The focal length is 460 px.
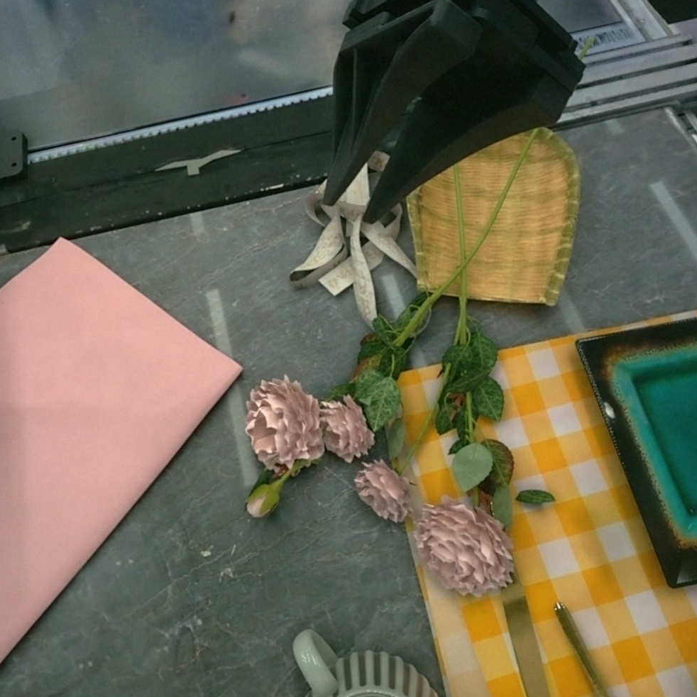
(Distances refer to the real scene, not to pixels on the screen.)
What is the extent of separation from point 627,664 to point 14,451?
545 millimetres

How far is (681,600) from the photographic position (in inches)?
14.39

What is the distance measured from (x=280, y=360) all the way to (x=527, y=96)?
1.035 feet

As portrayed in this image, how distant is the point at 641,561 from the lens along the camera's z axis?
37.6 centimetres

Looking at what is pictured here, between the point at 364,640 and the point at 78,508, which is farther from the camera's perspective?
the point at 78,508

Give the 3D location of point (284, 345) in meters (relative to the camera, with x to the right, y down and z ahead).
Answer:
(-0.063, -0.003, 0.456)

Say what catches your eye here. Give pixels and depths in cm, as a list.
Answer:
- white ribbon [332, 276]: 47.4 cm
- fork [582, 653]: 35.1 cm

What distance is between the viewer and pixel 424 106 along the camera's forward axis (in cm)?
26.5

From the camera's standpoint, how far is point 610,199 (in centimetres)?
50.2

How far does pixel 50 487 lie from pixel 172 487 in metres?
0.107

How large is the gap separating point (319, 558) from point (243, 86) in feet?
1.802

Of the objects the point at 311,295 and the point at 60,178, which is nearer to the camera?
the point at 311,295

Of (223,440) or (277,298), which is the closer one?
(223,440)

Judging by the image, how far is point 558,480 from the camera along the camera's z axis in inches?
15.72

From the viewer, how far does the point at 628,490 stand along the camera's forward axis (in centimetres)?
39.5

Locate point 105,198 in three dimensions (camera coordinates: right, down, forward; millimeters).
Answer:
(-278, -172, 523)

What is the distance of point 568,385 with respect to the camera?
16.76 inches

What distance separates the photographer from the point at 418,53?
0.601 feet
